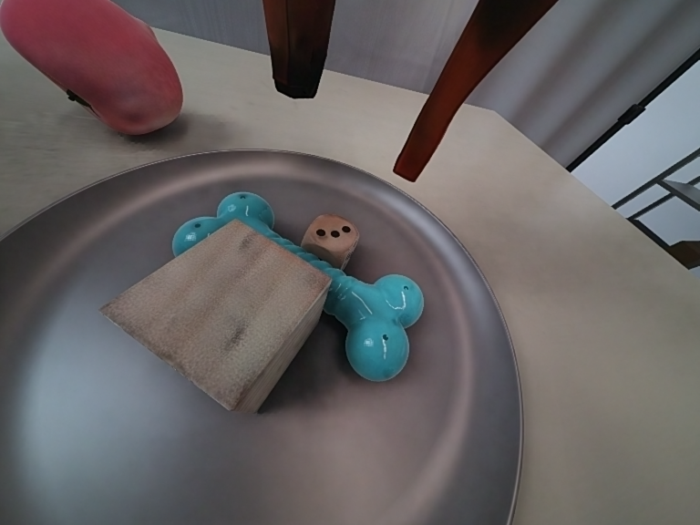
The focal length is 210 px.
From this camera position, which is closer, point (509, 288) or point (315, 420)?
point (315, 420)

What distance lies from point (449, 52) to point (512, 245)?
1.697ft

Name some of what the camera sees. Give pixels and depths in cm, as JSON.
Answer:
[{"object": "pink toy peach", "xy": [87, 59], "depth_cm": 12.8}, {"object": "plain wooden block", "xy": [231, 325], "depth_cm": 6.4}]

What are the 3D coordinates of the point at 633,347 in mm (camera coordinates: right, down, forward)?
(223, 67, 169)

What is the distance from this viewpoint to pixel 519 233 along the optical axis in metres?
0.227

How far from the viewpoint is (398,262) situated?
162 millimetres

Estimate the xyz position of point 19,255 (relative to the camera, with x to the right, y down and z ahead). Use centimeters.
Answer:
(-15.0, -0.3, 9.8)

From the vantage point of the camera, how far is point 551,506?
9.9 cm

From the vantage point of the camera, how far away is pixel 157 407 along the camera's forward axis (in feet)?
0.285

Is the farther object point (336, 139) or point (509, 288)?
point (336, 139)

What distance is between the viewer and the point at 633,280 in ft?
0.740

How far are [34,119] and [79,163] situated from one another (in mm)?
67

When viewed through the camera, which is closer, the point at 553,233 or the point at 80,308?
the point at 80,308

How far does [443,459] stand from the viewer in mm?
98

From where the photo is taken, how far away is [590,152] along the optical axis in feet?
2.498

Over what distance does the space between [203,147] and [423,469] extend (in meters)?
0.270

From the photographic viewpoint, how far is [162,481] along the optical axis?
7.6 cm

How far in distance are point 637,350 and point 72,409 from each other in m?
0.343
